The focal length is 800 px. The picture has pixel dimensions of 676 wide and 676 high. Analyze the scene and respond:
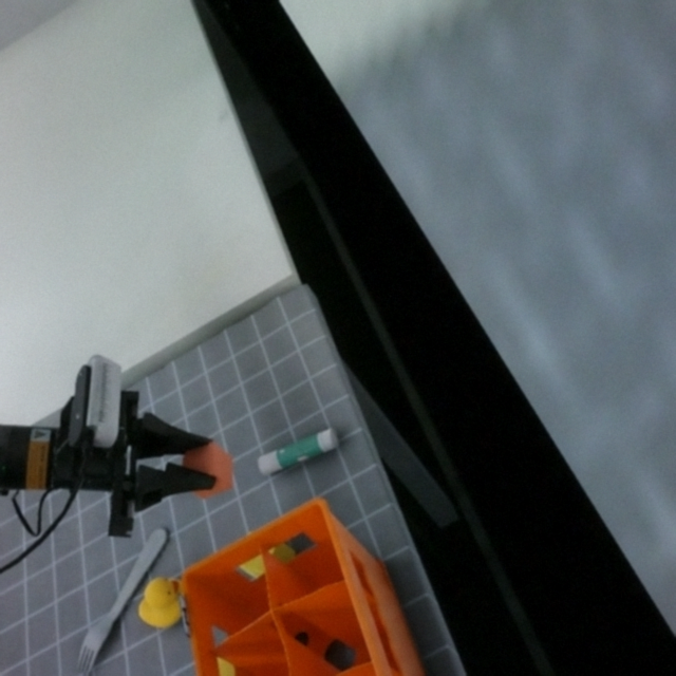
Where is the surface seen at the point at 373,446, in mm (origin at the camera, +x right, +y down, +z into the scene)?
(36, 111, 821)

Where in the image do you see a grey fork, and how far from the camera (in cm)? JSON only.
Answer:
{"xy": [89, 642], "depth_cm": 79.2}

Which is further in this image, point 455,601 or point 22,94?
point 22,94

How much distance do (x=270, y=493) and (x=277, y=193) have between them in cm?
166.8

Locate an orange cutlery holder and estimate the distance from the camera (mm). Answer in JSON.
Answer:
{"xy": [329, 589], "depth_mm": 599}

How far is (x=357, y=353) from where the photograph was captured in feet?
6.154

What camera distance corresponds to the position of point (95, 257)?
119.2cm

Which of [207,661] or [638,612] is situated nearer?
[207,661]

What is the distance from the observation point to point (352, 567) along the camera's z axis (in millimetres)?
605

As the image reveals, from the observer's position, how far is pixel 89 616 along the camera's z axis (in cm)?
82.7

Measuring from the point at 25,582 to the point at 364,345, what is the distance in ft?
3.607

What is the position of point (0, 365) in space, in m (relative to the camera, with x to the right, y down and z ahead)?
(-0.479, 0.040, 1.134)

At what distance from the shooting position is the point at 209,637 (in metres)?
0.625

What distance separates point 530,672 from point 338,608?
82.7 cm

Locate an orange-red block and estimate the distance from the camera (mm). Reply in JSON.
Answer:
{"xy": [217, 457], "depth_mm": 749}

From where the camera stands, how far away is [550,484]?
1482 mm

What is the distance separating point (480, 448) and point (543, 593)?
316 millimetres

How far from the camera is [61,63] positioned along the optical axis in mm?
1689

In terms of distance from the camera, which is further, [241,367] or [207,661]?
[241,367]

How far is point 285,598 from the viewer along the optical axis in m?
0.634
